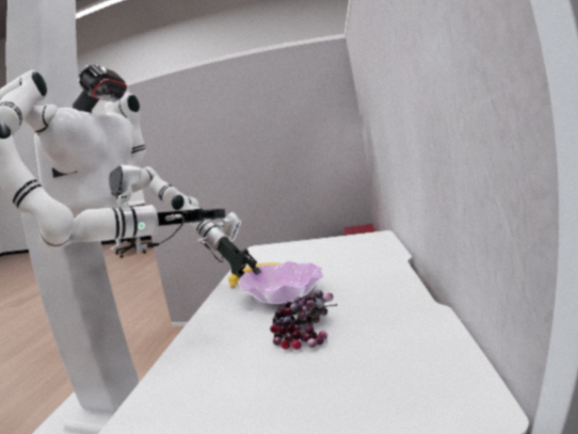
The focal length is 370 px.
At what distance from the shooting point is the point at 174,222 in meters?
0.689

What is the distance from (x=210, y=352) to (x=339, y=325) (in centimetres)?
26.6

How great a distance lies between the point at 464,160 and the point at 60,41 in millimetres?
1167

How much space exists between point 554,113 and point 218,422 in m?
0.558

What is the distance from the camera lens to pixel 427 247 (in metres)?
0.941

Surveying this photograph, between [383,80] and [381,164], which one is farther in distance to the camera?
[381,164]

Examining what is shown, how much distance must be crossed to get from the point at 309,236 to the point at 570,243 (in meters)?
2.068

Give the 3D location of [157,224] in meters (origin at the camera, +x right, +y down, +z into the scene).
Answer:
(-0.243, 0.014, 0.659)

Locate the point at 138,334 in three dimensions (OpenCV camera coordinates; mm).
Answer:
(-1107, 864, 2500)

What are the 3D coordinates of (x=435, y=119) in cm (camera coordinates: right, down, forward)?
(30.7, -20.2, 72.2)

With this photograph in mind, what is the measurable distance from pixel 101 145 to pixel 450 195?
0.824 meters

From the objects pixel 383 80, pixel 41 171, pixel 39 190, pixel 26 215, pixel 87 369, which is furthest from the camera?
pixel 383 80

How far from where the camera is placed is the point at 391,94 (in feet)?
3.722

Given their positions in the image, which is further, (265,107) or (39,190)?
(265,107)

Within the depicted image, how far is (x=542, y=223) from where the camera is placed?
0.350 meters

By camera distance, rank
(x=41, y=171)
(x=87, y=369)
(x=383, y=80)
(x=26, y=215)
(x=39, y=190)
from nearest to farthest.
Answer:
(x=39, y=190) < (x=41, y=171) < (x=26, y=215) < (x=87, y=369) < (x=383, y=80)

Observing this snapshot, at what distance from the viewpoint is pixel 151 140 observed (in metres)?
2.370

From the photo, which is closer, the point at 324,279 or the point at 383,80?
the point at 324,279

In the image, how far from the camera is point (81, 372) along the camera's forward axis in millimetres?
1003

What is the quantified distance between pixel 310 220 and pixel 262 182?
379 millimetres

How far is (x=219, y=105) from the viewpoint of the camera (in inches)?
89.33

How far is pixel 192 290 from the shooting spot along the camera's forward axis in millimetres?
2524

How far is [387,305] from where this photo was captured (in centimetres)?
79.9
